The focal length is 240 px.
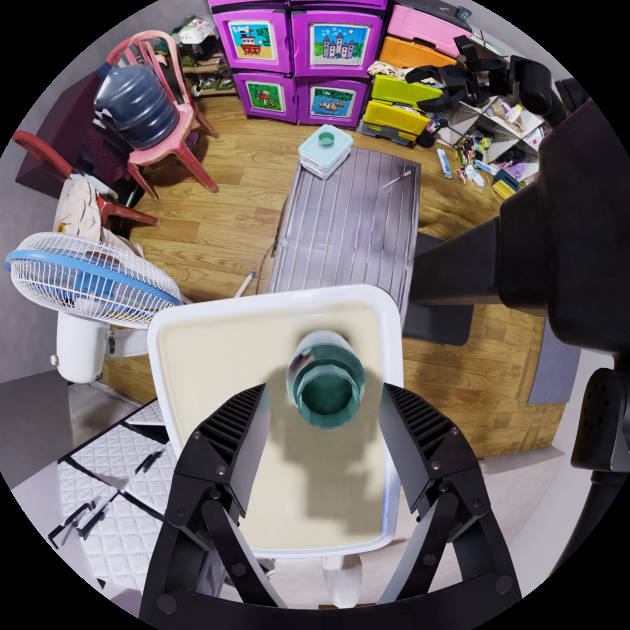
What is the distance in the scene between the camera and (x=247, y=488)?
8.0 cm

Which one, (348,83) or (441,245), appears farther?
(348,83)

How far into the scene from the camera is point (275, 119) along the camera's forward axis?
111.9cm

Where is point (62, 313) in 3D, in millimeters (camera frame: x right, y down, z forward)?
(-447, -2, 262)

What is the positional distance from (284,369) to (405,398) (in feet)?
0.481

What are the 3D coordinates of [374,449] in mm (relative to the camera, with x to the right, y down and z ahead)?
(66, 150, 236)

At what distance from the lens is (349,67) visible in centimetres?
66.0

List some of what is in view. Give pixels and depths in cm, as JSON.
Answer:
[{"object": "beige cloth", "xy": [373, 68], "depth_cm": 64.1}, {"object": "water jug", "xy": [152, 122], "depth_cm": 60.3}, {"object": "red chair", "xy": [129, 213], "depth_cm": 91.7}, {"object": "green bottle", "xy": [330, 396], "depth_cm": 14.0}]

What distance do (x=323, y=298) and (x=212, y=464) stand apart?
6.88 inches

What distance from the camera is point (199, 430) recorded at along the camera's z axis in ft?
0.278

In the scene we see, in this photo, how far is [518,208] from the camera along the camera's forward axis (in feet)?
0.965

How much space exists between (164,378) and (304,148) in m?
0.554

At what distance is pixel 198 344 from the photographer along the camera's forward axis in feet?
0.755

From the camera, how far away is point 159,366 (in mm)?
223

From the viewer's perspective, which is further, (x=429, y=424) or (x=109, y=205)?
(x=109, y=205)

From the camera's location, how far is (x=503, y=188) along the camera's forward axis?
3.676ft

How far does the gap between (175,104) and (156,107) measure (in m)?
0.305

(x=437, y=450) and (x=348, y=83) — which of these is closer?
(x=437, y=450)
